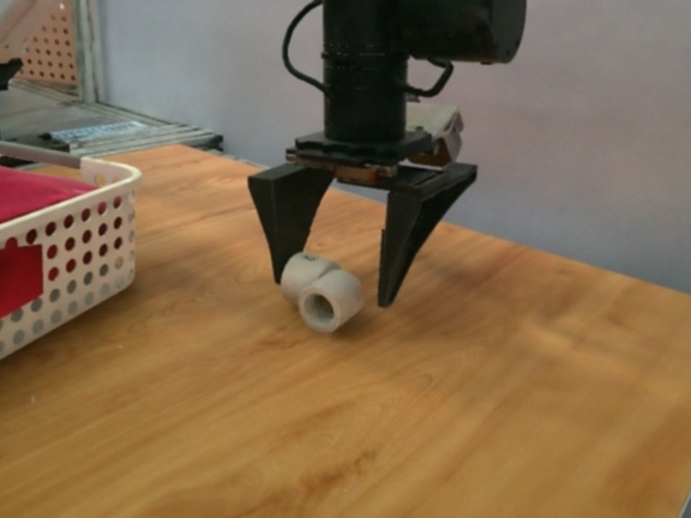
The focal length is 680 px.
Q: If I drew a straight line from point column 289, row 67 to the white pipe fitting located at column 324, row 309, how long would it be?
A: around 16.3 centimeters
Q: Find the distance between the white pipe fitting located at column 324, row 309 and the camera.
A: around 46.3 centimeters
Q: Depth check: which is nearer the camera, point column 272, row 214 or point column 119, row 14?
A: point column 272, row 214
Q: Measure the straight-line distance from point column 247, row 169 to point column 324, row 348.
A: around 42.4 centimeters
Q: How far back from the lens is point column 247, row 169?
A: around 81.6 centimeters
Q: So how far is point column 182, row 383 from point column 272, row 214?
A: around 13.6 centimeters
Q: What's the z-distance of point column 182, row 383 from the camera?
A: around 39.4 centimeters
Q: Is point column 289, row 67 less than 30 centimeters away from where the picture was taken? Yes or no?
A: no
